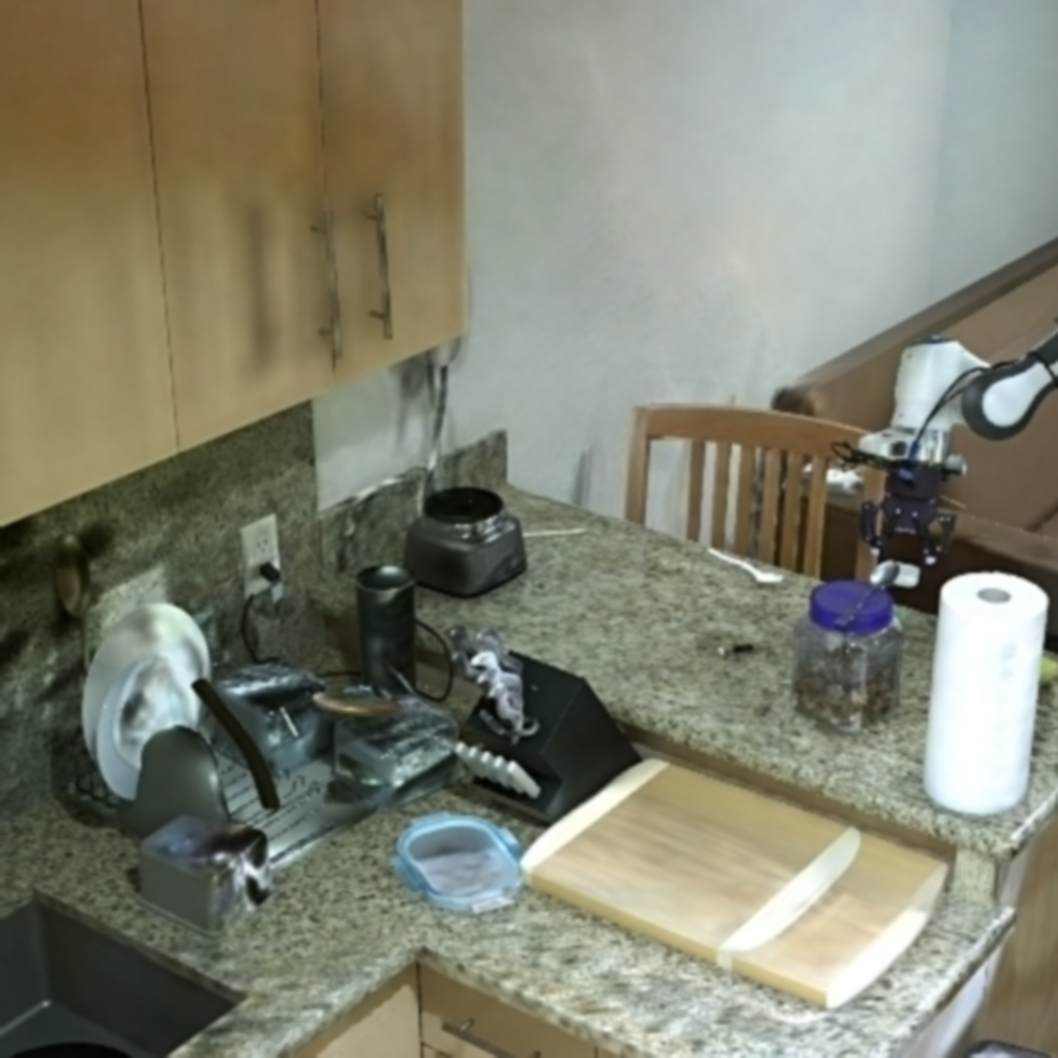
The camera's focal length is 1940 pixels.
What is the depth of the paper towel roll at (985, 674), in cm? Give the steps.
Physical span ≈ 30.6 cm
Endpoints: (972, 812), (996, 573)
Span in the image = sqrt((996 - 972)^2 + (812 - 573)^2) = 240 px
Distance = focal length * physical span / span in the image = 1940 * 30.6 / 240 = 247.3 cm
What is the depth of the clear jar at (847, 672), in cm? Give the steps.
Physical span ≈ 14.5 cm
Endpoints: (793, 669), (899, 676)
Span in the image = sqrt((899 - 793)^2 + (676 - 669)^2) = 106 px
Distance = focal length * physical span / span in the image = 1940 * 14.5 / 106 = 265.4 cm
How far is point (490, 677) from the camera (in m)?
2.451
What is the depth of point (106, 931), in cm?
238.8
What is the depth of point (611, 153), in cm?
339.4
